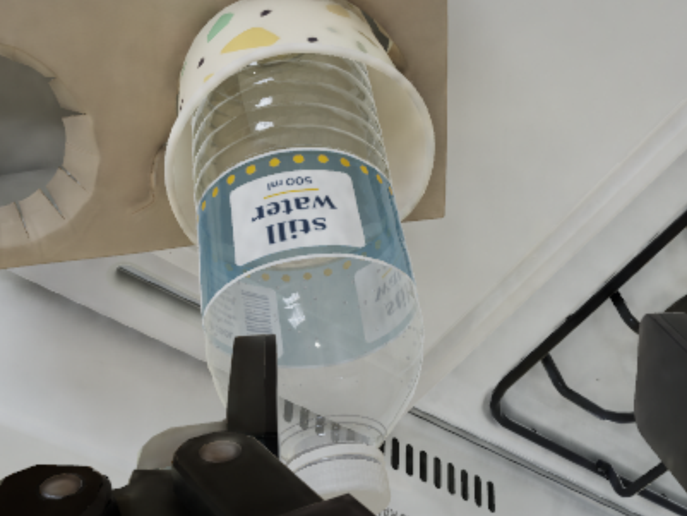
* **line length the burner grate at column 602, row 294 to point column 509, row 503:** 148 millimetres.
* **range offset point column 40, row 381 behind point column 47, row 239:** 97 millimetres.
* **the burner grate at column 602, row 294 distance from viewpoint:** 570 millimetres.
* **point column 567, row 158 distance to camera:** 461 millimetres.
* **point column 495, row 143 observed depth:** 451 millimetres.
